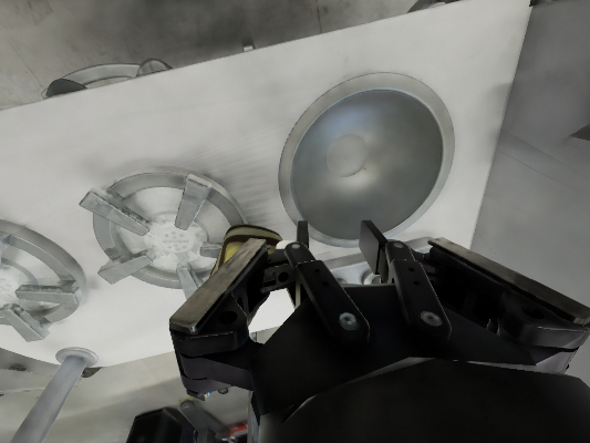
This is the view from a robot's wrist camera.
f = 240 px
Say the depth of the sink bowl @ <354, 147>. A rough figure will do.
~11 inches.
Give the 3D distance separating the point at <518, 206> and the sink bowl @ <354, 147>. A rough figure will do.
~6 inches.
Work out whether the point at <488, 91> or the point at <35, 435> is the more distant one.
The point at <35, 435>.
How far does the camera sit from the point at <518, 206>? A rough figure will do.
~8 inches.
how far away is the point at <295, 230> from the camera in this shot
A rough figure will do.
~10 inches.
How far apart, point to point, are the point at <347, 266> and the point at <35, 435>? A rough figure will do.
~14 inches.
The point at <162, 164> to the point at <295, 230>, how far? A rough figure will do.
~5 inches.
